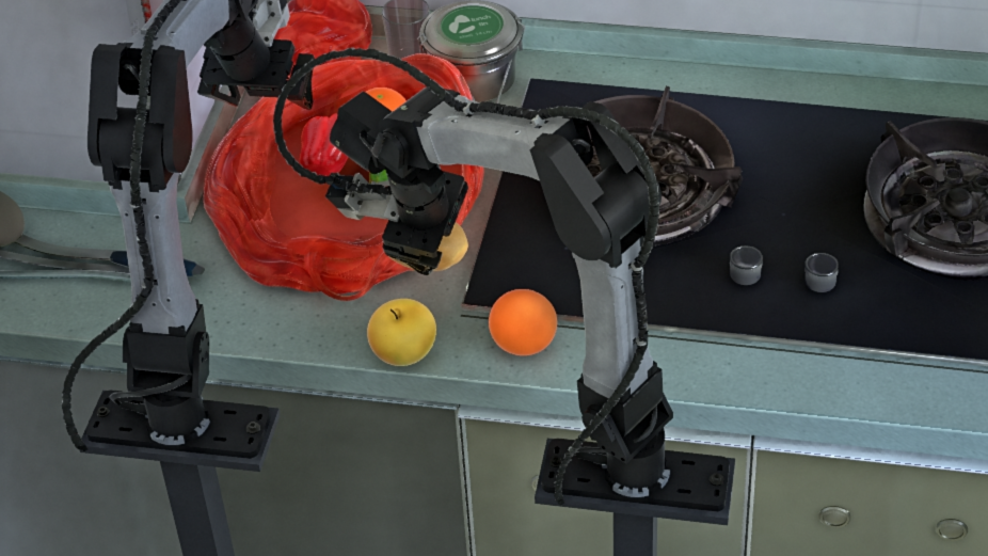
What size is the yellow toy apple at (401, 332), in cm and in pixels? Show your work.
Actual size ≈ 8.0 cm
Edge pixels: (367, 332), (436, 332)
Size in the image = 436 - 367 = 69 px
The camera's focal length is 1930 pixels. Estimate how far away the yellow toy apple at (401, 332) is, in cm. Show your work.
Distance = focal length * actual size / size in the image = 1930 * 8.0 / 69 = 223.8 cm
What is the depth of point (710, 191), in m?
2.428
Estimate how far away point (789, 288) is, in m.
2.316
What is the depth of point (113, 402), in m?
2.195
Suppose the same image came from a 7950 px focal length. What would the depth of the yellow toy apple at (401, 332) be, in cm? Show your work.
Distance = focal length * actual size / size in the image = 7950 * 8.0 / 69 = 921.7 cm
